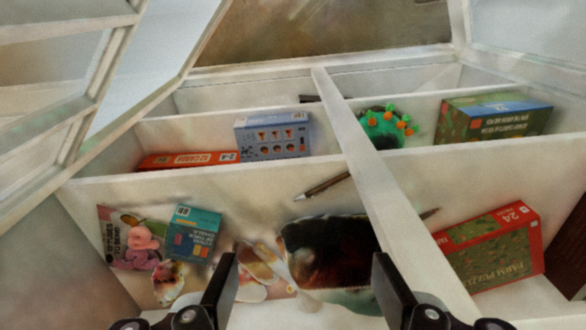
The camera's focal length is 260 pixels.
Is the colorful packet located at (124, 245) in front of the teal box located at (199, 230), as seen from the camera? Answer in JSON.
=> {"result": false}
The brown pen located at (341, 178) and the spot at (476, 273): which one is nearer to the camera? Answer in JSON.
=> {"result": "brown pen located at (341, 178)"}
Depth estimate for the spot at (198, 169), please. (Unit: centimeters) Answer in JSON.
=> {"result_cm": 45.6}
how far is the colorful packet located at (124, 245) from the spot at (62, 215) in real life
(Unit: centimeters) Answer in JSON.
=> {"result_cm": 12.0}
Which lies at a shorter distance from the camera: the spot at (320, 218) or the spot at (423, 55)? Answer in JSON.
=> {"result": "spot at (320, 218)"}
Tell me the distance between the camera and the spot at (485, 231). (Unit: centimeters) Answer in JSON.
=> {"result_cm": 50.0}
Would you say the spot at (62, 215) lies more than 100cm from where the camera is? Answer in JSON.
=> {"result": false}
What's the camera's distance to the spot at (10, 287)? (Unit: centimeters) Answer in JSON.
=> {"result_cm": 37.9}
